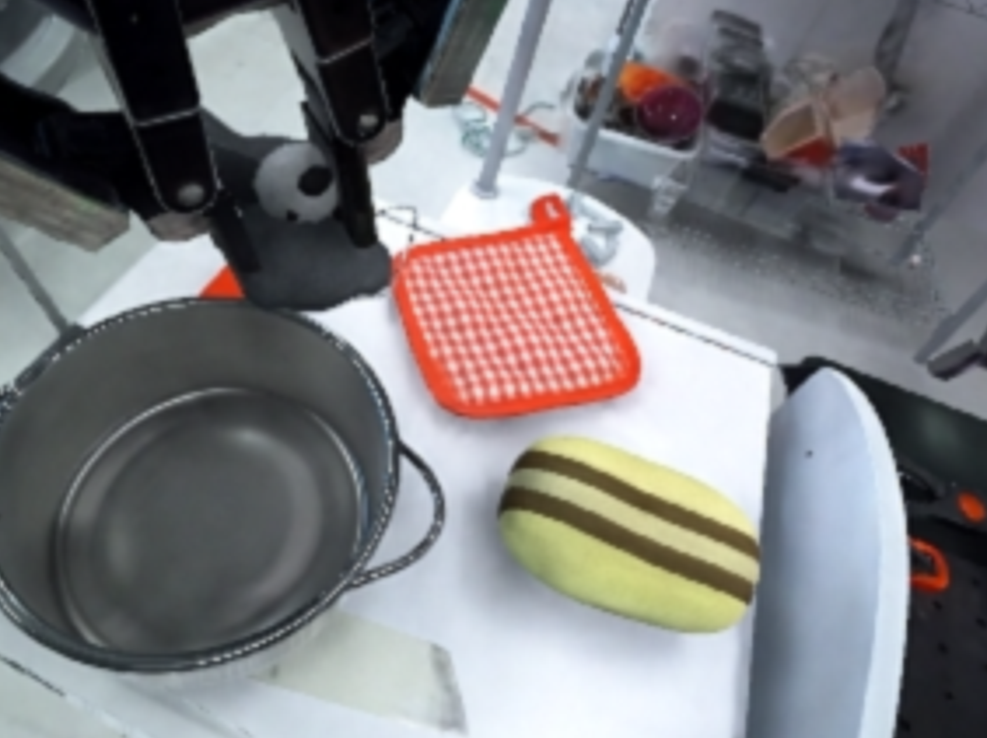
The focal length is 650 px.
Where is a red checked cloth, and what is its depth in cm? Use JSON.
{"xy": [488, 292], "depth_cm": 32.3}
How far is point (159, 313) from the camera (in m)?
0.228
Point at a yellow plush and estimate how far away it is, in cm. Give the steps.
Location: (701, 568)
Edges: (605, 611), (655, 461)
Apparent size = sqrt((655 - 605)^2 + (611 - 461)^2) = 158 px
Actual size: about 5.2 cm
Distance from the camera = focal length * actual size / apparent size = 650 * 5.2 / 158 = 21.4 cm
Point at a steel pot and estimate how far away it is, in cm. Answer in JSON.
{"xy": [208, 480], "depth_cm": 24.7}
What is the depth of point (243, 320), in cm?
24.0
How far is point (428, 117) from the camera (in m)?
1.836
